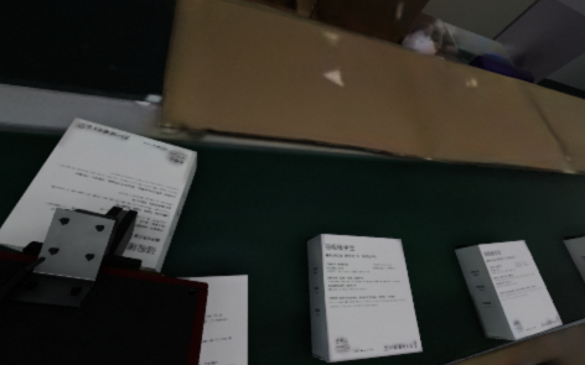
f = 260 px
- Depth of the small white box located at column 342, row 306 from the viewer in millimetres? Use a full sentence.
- Along the camera's viewing axis, the small white box located at column 342, row 306 is 283 mm out.
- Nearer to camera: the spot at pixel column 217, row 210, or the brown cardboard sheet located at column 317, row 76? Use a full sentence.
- Weighing the spot at pixel column 217, row 210 against the brown cardboard sheet located at column 317, row 76 for camera distance, the nearer is the spot at pixel column 217, row 210.
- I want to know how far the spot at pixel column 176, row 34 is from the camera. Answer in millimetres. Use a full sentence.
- The distance between the lens and the spot at pixel column 176, row 34 is 408 mm.
